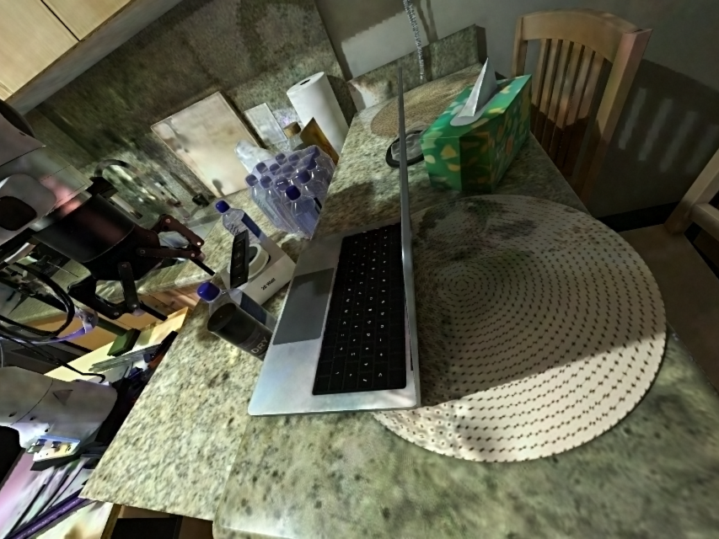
(1) How far away from the viewer does the green tissue box @ (496,114) sit? Tell me briefly.
Solution: Looks like 386 millimeters.
(2) How far does the round woven placemat @ (520,333) lie from the point of view of this shot? Tell me briefly.
Solution: About 268 millimeters from the camera.
(3) I'd like the distance from the camera to the wooden chair @ (601,34). Tell me briefly.
Solution: It's 479 millimeters away.
(4) Estimate depth: the surface at (654,299). Tell me briefly.
Solution: Roughly 233 millimeters from the viewpoint.
(5) Taking 290 millimeters as the threshold, is the grey laptop @ (337,294) beyond it from the camera?
Solution: yes
(6) Which has the larger depth value, the cutting board @ (189,135) or the surface at (101,203)? Tell me briefly.
Solution: The cutting board @ (189,135) is more distant.
(7) From the green tissue box @ (496,114), how far is the round woven placemat @ (520,333)? Tell me briefly.
Solution: ~329 millimeters
(8) How do the surface at (560,383) and the surface at (717,96) compare, which is closer to the camera? Tell me briefly.
Solution: The surface at (560,383) is the nearer one.
